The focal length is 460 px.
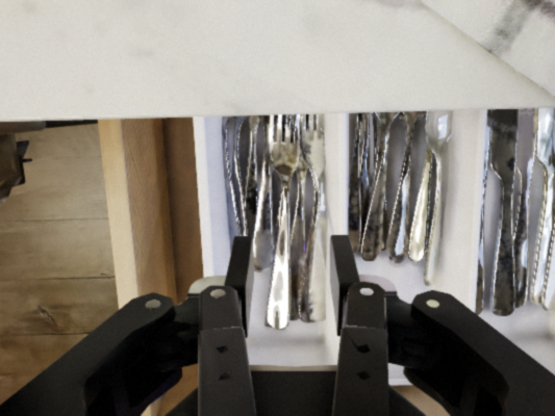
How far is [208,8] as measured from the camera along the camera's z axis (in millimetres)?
179

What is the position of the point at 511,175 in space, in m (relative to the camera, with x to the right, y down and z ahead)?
(0.179, -0.025, 0.351)

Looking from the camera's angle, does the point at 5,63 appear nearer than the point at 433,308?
No

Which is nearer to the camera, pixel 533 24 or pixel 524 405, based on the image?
pixel 524 405

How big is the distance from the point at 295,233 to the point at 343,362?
0.251 meters

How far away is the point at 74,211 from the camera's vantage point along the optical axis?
1.145 metres

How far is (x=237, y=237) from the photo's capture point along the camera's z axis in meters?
0.180

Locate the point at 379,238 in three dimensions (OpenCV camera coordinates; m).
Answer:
(0.080, 0.024, 0.360)

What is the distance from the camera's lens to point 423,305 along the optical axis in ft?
0.435

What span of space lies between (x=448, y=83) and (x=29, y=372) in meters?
1.371

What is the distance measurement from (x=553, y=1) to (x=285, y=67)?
0.103m

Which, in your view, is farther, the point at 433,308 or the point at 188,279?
the point at 188,279

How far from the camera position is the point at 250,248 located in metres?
0.173

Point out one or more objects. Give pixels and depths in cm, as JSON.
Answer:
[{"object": "silverware", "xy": [523, 217], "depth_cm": 35.7}, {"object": "fork", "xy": [279, 281], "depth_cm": 36.8}]

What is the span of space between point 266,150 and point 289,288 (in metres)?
0.111

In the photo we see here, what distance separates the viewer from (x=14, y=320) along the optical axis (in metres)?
1.210

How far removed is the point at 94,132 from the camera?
1.104 metres

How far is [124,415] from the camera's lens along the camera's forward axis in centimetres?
12.6
